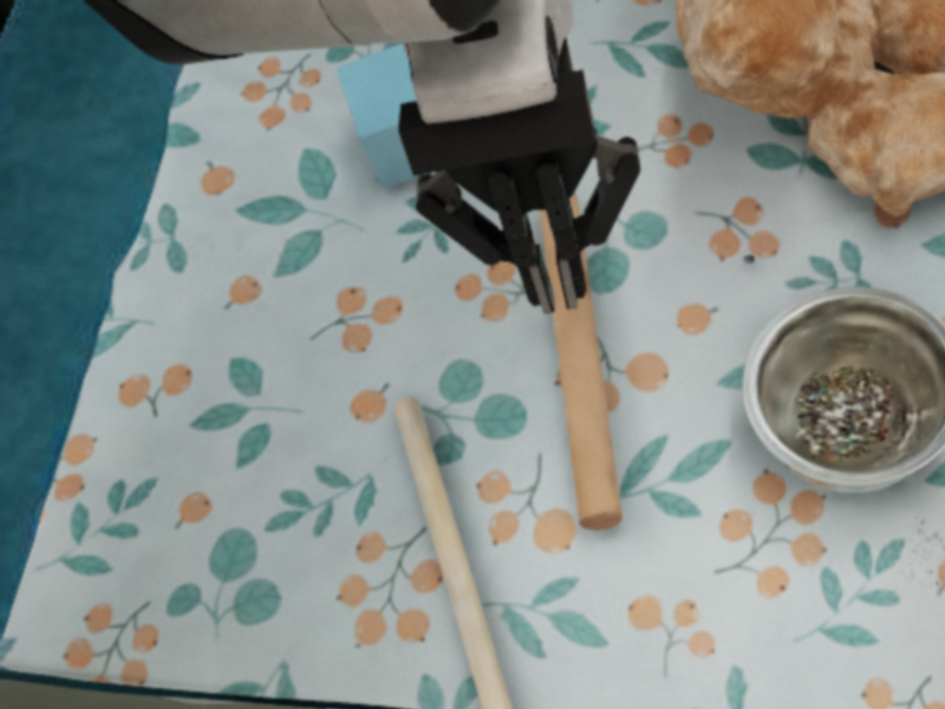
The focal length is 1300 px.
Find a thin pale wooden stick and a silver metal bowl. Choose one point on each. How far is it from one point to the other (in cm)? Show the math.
Thin pale wooden stick: pixel (458, 583), depth ≈ 79.4 cm
Silver metal bowl: pixel (879, 337), depth ≈ 81.9 cm
Offset across the image ≈ 30.3 cm
Depth offset = 81.9 - 79.4 = 2.5 cm
Distance = sqrt(offset across the image^2 + depth offset^2) = sqrt(30.3^2 + 2.5^2) = 30.4 cm
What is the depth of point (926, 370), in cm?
80.6
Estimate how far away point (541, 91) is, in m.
0.595
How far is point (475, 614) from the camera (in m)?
0.787
